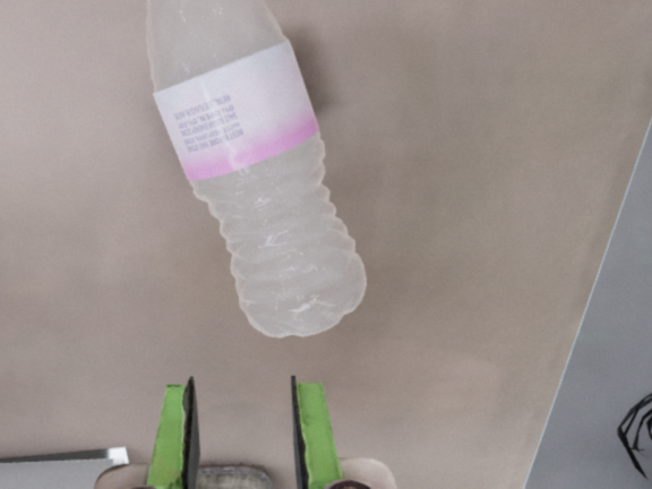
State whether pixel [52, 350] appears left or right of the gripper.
left
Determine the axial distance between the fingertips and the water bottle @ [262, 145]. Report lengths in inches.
about 3.2 in
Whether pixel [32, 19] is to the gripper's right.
no
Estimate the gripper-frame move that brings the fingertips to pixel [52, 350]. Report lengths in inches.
left 3.8 in, down 2.4 in and forward 5.4 in
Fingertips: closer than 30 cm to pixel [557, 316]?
yes
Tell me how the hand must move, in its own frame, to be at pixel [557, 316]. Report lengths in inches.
right 6.3 in, down 1.7 in and forward 5.4 in
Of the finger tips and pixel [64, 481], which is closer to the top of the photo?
the finger tips
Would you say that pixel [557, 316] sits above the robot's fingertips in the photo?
yes
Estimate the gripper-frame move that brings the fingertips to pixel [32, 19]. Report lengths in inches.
left 3.4 in, up 3.8 in and forward 5.4 in
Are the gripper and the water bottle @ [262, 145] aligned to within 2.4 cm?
no
